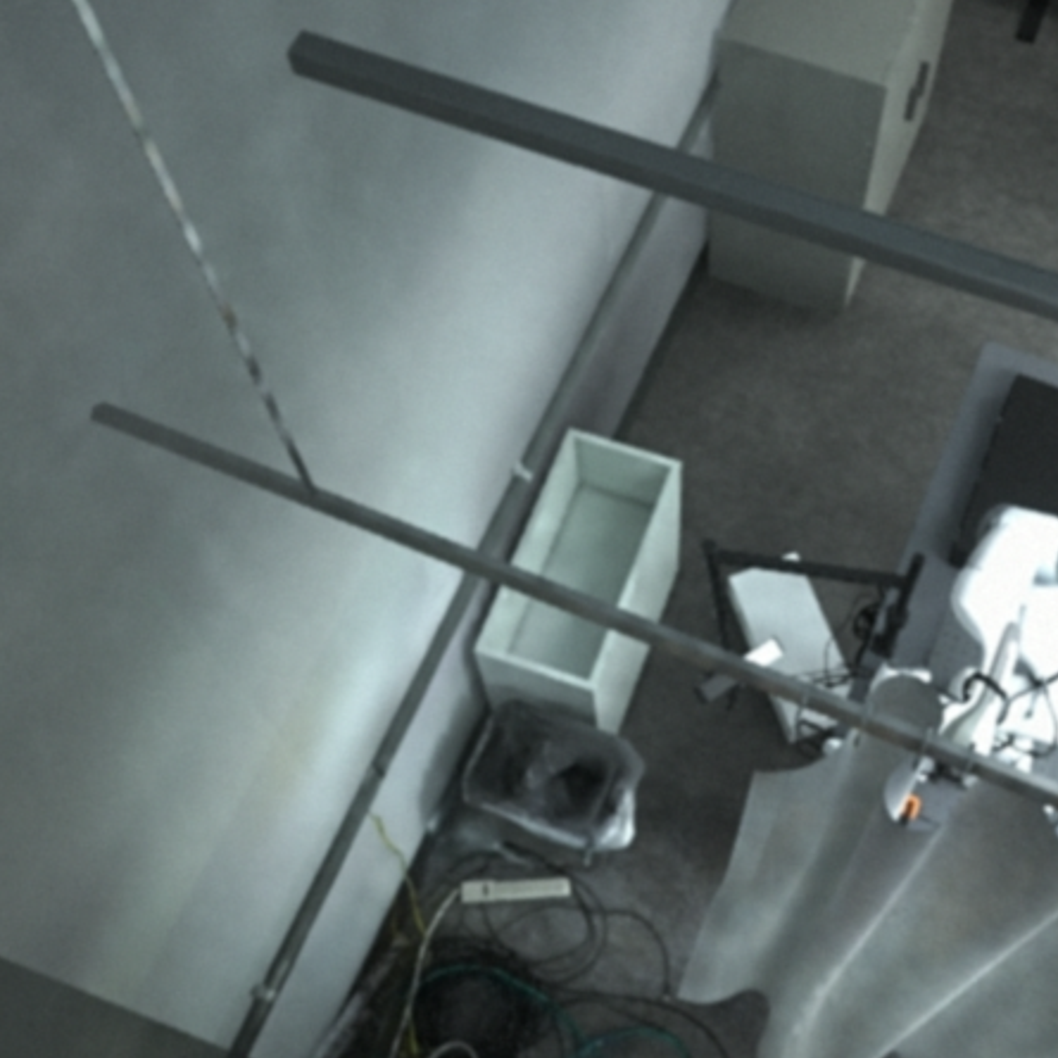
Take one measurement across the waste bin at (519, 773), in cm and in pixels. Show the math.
True size ≈ 39.6 cm
Edge pixels: (473, 755), (632, 814)
Size in the image = √((632 - 473)² + (814 - 755)²) = 170 px
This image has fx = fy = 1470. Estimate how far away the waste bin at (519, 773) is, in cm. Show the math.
Distance from the camera = focal length · true size / size in the image = 1470 · 39.6 / 170 = 342.4 cm
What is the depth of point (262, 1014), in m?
2.82
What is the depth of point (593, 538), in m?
3.81
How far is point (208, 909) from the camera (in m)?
2.46
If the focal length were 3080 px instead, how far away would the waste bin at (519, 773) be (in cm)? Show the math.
Distance from the camera = focal length · true size / size in the image = 3080 · 39.6 / 170 = 717.5 cm
